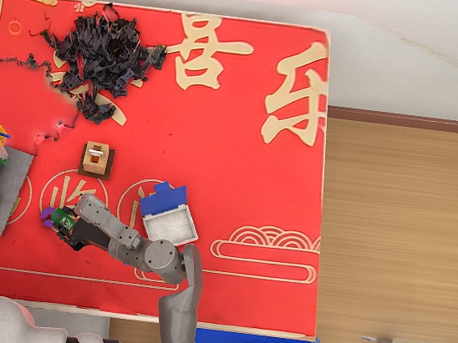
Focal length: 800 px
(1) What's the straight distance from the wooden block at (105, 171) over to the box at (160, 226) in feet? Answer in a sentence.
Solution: The straight-line distance between the wooden block at (105, 171) and the box at (160, 226) is 0.6 ft.
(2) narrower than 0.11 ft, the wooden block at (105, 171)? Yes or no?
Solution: No
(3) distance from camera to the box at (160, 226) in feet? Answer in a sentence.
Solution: The photo places the box at (160, 226) at a depth of 5.6 ft.
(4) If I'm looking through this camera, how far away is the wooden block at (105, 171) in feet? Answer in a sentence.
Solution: As far as I can tell, the wooden block at (105, 171) is 5.7 ft from the camera.
